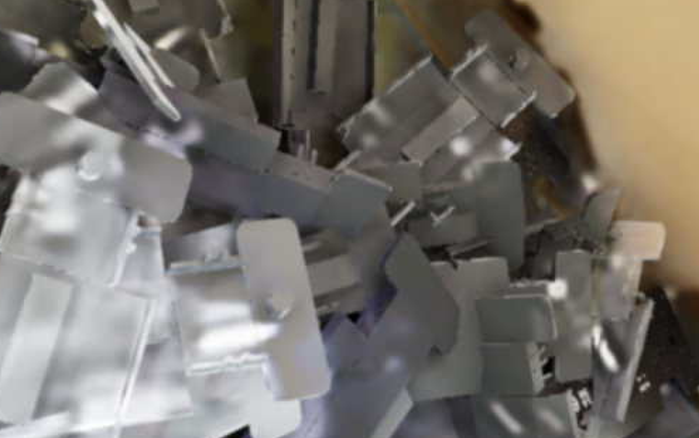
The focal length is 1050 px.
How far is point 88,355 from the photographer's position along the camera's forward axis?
25.8 cm

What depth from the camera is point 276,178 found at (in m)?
0.323

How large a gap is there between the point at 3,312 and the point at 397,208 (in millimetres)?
157

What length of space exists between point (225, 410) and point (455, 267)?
0.112 metres

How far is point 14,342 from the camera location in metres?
0.247

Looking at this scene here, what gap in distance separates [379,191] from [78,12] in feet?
0.341

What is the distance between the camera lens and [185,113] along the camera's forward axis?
0.308 meters

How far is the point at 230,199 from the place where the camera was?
336 mm

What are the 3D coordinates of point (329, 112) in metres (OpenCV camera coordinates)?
(-0.007, -0.040, 0.403)

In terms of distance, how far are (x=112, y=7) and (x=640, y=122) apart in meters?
0.210

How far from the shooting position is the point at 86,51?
12.70 inches

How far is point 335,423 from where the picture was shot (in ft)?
1.082

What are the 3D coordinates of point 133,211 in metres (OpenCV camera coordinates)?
(-0.053, -0.002, 0.264)

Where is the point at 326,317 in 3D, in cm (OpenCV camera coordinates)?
(-0.7, 3.2, 33.9)

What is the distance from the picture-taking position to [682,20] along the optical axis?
37.9 centimetres

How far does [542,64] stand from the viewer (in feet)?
1.364
